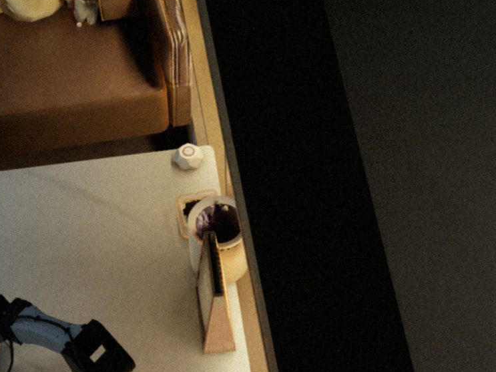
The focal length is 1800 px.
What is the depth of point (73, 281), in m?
3.927
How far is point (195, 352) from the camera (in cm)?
381.3
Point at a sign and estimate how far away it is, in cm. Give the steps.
Location: (216, 314)
Endpoints: (203, 237), (219, 352)
Span in pixels = sqrt((219 - 203)^2 + (352 - 237)^2) = 116 px
Physical span: about 25.5 cm
Distance from the camera = focal length * physical span / span in pixels = 1800 * 25.5 / 116 = 395.7 cm
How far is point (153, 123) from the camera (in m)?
4.703
